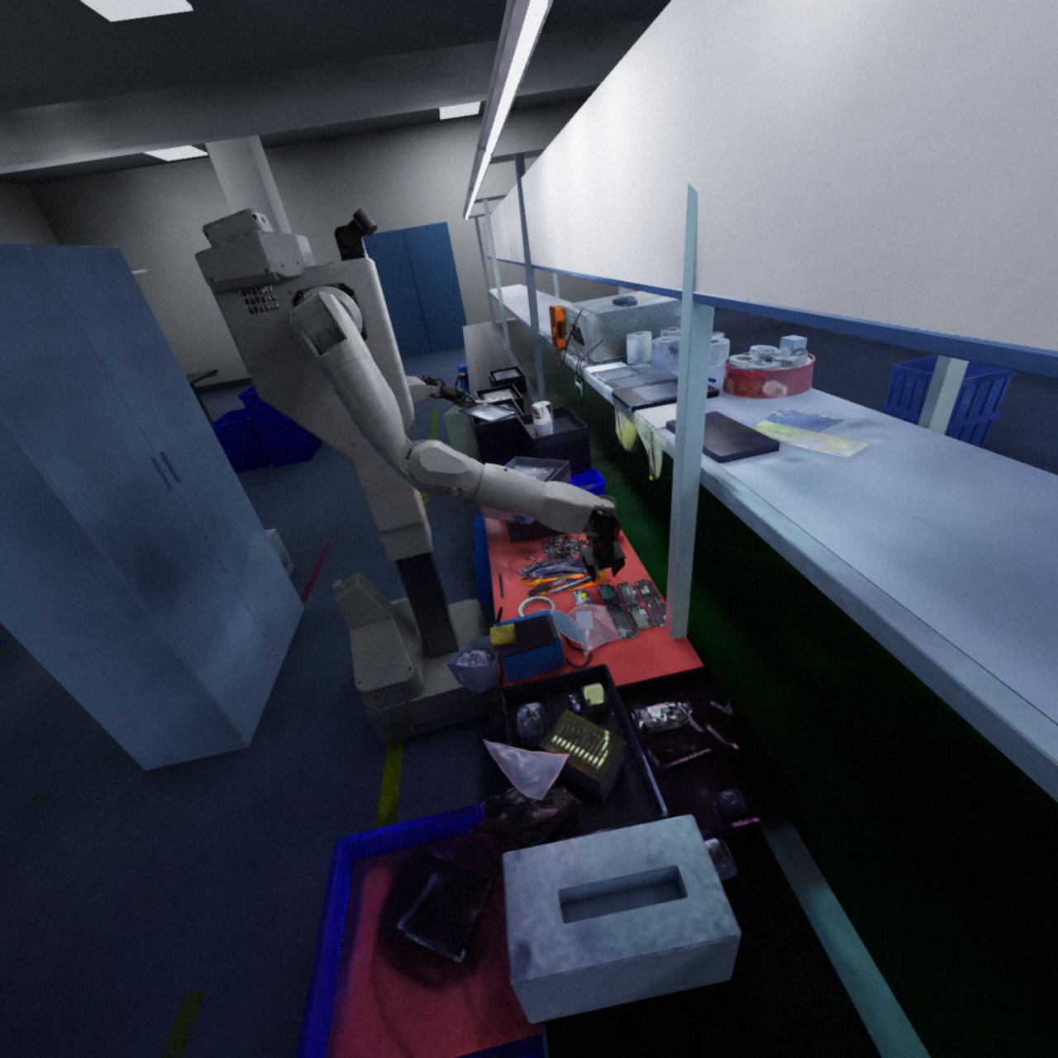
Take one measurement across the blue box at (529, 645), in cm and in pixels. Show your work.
Real size ≈ 14.4 cm
Opposite edges: (498, 654), (561, 637)
Size in pixels = sqrt((561 - 498)^2 + (654 - 637)^2) = 65 px
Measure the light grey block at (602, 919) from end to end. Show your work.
Real size ≈ 27.4 cm
Opposite edges: (507, 940), (725, 892)
Size in pixels = sqrt((725 - 507)^2 + (940 - 892)^2) = 223 px
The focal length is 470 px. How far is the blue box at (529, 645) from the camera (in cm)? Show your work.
Depth = focal length * real size / size in pixels = 470 * 14.4 / 65 = 104.1 cm
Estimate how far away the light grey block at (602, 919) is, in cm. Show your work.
Depth = focal length * real size / size in pixels = 470 * 27.4 / 223 = 57.7 cm
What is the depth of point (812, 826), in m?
0.756
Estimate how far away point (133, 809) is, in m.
1.766
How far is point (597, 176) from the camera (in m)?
1.129
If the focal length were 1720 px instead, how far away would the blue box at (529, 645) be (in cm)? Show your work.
Depth = focal length * real size / size in pixels = 1720 * 14.4 / 65 = 381.0 cm
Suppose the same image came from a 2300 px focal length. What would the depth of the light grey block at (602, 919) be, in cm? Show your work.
Depth = focal length * real size / size in pixels = 2300 * 27.4 / 223 = 282.6 cm
